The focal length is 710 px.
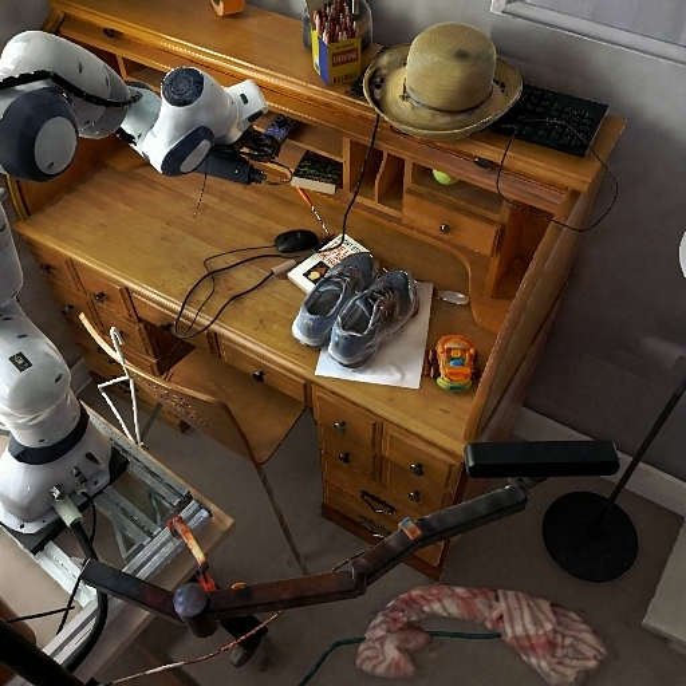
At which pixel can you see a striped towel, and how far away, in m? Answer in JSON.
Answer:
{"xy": [511, 614], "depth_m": 1.850}

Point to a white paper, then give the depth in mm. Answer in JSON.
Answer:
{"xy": [391, 354], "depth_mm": 1478}

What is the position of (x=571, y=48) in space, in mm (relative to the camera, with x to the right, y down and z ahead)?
(409, -526, 1267)

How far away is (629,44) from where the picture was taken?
118.8 centimetres

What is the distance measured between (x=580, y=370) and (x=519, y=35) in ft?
2.919

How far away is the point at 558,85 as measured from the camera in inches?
52.29

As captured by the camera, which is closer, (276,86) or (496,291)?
(276,86)

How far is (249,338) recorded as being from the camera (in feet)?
4.952

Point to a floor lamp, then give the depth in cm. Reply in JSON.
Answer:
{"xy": [592, 556], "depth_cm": 193.0}

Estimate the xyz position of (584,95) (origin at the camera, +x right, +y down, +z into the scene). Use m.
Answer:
(0.449, -0.459, 1.315)

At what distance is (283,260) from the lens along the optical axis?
5.399 ft

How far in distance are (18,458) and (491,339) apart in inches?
36.71

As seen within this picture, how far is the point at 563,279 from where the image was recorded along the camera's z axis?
5.047 ft

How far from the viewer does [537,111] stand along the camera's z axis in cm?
124.4

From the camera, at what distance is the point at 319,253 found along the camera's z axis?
64.27 inches

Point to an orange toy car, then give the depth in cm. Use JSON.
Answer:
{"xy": [454, 366], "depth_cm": 138.5}

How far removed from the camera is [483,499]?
0.882m

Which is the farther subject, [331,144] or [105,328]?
[105,328]

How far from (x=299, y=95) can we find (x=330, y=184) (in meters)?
0.207

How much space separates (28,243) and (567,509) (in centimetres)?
161.6

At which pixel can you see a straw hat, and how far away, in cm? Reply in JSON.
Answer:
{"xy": [442, 66], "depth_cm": 115.4}

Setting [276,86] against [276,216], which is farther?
[276,216]
